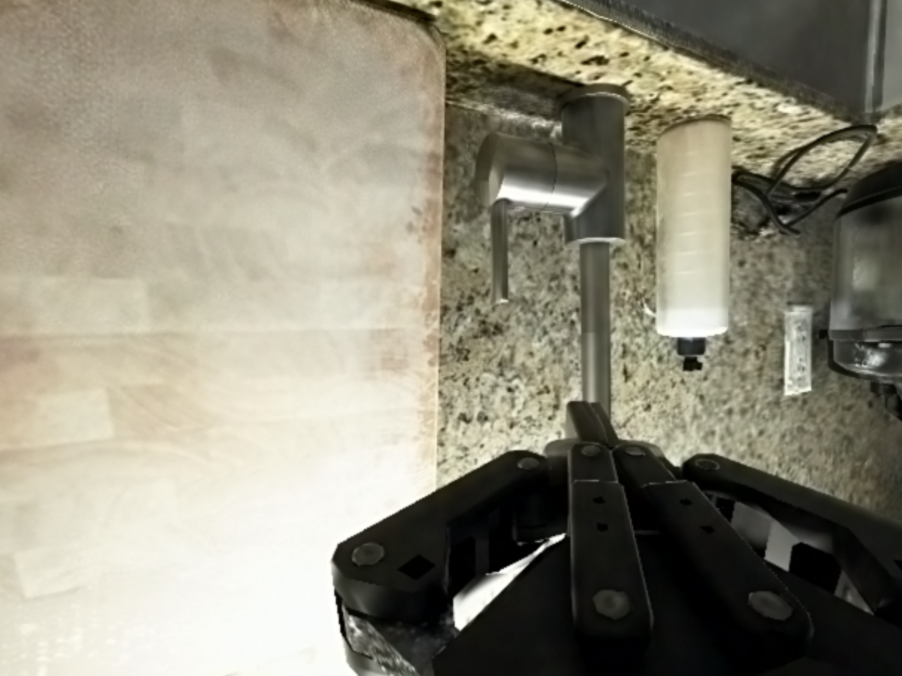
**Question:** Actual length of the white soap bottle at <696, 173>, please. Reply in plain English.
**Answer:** Estimated 17.7 centimeters.

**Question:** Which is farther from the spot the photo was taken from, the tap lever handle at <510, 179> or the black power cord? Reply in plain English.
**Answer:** The black power cord is more distant.

